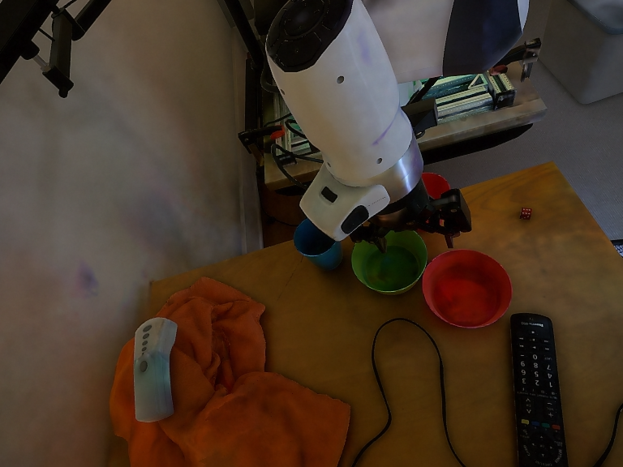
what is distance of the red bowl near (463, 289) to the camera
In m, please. The distance between the camera and the red bowl near (463, 289) comes out to 0.550 m.
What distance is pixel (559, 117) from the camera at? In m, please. The camera sees pixel (559, 117) at a depth of 1.517 m.
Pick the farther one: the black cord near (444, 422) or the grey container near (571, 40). Between the black cord near (444, 422) and the grey container near (571, 40), the more distant from the lens is the grey container.
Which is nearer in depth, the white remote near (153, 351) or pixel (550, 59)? Between the white remote near (153, 351) and pixel (550, 59), the lens is nearest to the white remote near (153, 351).
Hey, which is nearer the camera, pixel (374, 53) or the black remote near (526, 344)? For pixel (374, 53) versus the black remote near (526, 344), closer to the camera is pixel (374, 53).
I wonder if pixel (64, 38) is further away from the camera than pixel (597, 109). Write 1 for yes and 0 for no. 0
